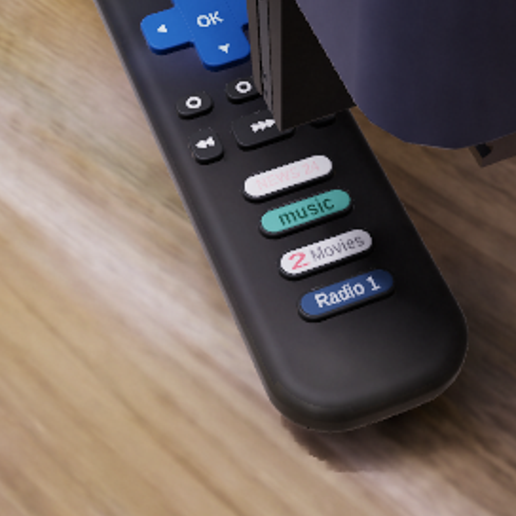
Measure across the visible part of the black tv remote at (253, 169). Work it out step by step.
True size: about 4.0 cm
Endpoints: (182, 201), (358, 123)
Size in the image = sqrt((358 - 182)^2 + (201 - 123)^2) = 193 px
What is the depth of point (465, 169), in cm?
26.8
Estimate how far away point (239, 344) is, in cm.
24.7
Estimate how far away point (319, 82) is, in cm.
19.7
